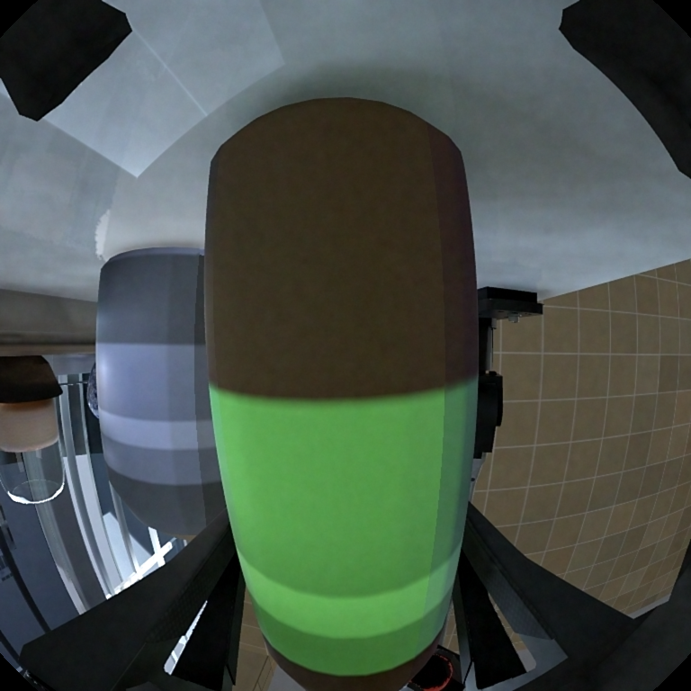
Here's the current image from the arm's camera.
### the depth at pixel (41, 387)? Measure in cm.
It's 27.1 cm away.

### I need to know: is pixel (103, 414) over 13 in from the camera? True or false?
false

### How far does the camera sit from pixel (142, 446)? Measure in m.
Somewhere near 0.149 m.

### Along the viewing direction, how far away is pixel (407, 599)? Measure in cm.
I'd estimate 5.3 cm.

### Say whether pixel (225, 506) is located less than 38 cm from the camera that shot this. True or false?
true

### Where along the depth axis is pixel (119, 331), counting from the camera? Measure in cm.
I'd estimate 14.9 cm.

